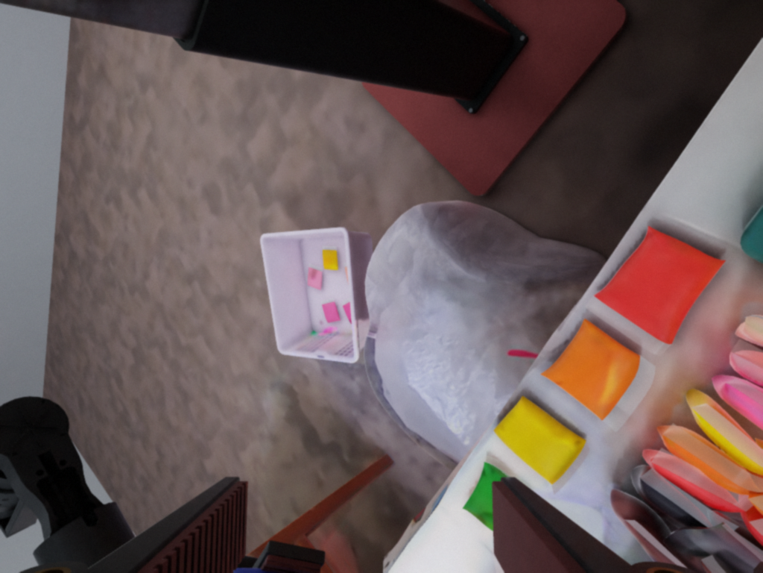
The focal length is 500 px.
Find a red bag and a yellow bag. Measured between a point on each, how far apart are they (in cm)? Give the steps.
Red bag: pixel (655, 291), depth ≈ 33.0 cm
Yellow bag: pixel (520, 432), depth ≈ 41.1 cm
Offset in the image plane ≈ 13.4 cm
Depth offset = 41.1 - 33.0 = 8.1 cm
Distance = √(offset in the image plane² + depth offset²) = √(13.4² + 8.1²) = 15.7 cm
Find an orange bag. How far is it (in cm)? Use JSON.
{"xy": [603, 368], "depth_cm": 36.0}
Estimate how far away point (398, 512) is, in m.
1.619
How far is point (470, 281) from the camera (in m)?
0.907
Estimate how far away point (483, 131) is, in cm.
115.2
